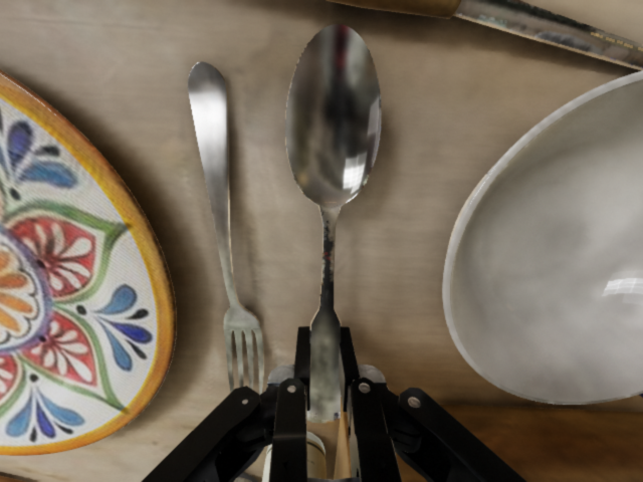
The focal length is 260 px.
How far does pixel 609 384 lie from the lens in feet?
0.446

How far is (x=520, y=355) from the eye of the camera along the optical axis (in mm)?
145

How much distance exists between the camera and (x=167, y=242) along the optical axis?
0.157 m

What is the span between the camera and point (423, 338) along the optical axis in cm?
18.5

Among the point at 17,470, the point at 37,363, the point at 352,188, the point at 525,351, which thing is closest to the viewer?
the point at 352,188

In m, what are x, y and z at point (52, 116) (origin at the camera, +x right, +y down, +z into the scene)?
(-0.125, -0.057, 0.117)

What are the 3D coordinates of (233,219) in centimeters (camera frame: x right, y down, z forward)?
(-5.3, -1.3, 15.4)

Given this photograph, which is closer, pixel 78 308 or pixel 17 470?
pixel 78 308

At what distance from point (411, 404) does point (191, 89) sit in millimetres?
173

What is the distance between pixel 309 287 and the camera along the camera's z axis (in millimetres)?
170

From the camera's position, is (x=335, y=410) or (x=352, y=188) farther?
(x=335, y=410)

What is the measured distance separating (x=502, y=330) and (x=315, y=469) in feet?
0.509

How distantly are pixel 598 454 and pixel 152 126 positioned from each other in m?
0.334

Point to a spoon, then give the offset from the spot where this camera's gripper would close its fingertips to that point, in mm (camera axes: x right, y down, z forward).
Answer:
(348,135), offset (11, -106, -36)

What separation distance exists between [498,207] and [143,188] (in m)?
0.200

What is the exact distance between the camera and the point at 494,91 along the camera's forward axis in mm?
139

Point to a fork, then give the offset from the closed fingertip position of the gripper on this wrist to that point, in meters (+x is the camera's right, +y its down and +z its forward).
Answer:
(207, 121), offset (-0.059, -0.120, -0.022)

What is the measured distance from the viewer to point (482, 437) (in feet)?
0.594

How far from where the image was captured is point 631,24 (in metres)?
0.133
